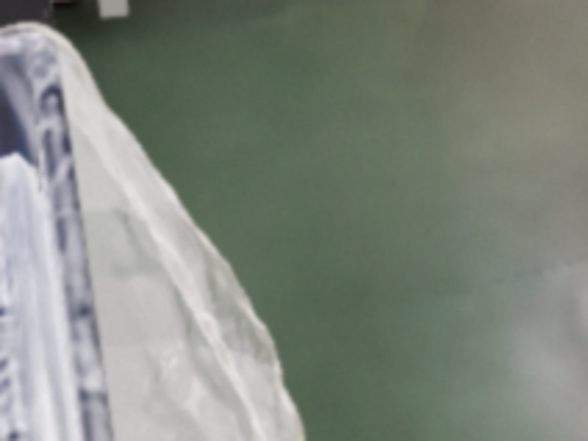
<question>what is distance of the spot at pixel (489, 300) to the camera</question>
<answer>2.71 m</answer>
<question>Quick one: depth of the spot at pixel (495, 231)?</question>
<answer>2.76 m</answer>
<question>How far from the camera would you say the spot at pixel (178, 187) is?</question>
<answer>2.80 m</answer>
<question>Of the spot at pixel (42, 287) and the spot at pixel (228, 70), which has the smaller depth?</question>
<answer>The spot at pixel (42, 287)</answer>
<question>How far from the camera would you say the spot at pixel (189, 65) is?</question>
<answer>2.89 m</answer>
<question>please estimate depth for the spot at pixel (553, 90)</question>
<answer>2.87 m</answer>
